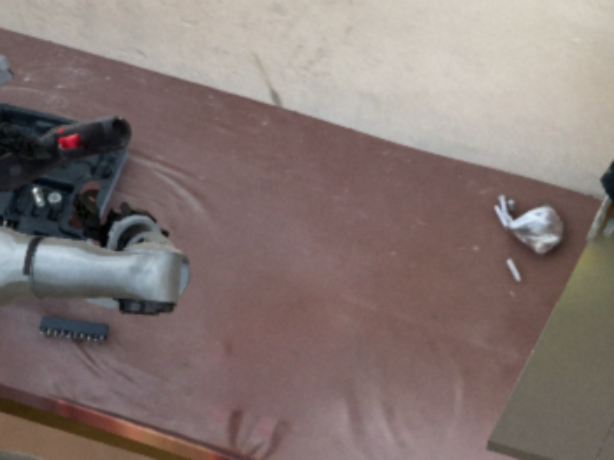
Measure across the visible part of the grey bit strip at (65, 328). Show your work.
Physical size ≈ 8.0 cm
Opposite edges: (40, 326), (107, 333)
Size in pixels = sqrt((107 - 40)^2 + (333 - 326)^2) = 67 px
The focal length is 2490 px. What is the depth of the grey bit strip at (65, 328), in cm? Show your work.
Distance from the camera = focal length * physical size / size in pixels = 2490 * 8.0 / 67 = 297.3 cm
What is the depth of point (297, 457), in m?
2.890
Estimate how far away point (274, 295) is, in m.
3.024
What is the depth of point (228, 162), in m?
3.143
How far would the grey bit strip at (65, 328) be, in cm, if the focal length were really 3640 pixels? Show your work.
Distance from the camera = focal length * physical size / size in pixels = 3640 * 8.0 / 67 = 434.6 cm
